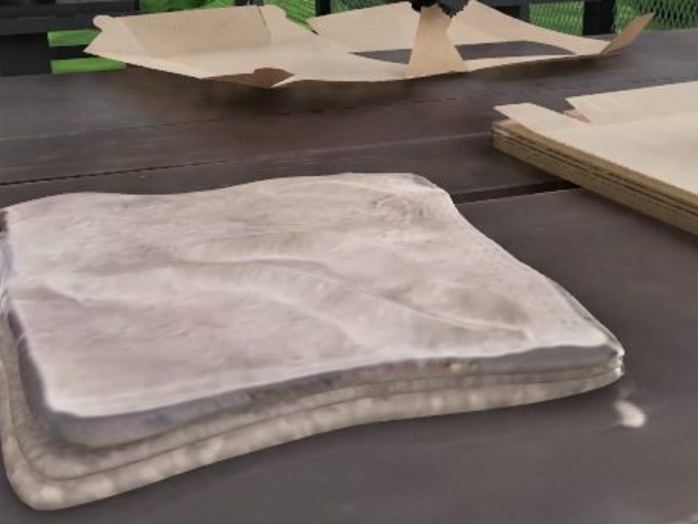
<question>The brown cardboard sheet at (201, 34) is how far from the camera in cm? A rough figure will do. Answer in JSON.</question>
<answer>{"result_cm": 82}</answer>
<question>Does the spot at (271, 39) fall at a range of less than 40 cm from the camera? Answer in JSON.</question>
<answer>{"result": false}</answer>
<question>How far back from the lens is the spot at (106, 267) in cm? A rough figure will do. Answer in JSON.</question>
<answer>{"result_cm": 35}</answer>
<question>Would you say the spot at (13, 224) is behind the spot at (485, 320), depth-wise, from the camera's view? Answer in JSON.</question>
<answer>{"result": true}</answer>
